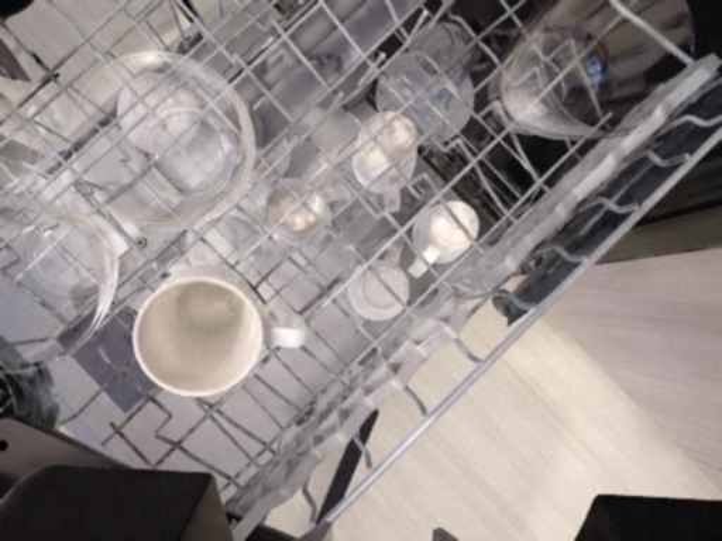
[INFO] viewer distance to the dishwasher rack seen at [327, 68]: 0.447 m
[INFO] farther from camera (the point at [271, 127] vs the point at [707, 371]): the point at [707, 371]
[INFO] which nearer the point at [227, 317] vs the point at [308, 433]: the point at [308, 433]
